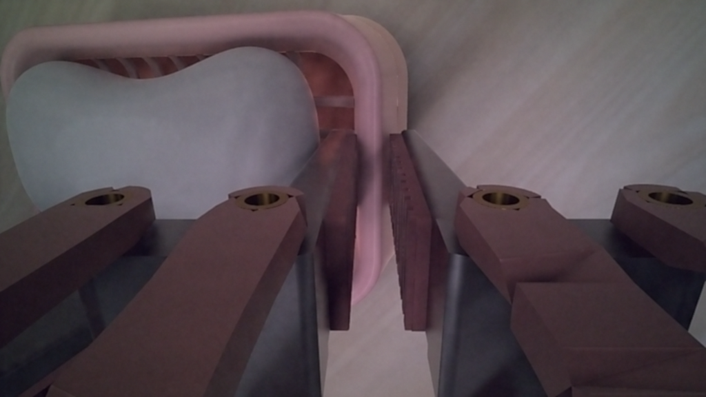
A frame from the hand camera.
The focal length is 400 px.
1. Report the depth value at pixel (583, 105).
13.2 centimeters.
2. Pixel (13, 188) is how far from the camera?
21.6 centimeters.
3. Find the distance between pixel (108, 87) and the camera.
10.2 centimeters.
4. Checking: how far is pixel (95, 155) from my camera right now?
10.2 centimeters.
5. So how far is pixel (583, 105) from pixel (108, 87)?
14.0 centimeters.
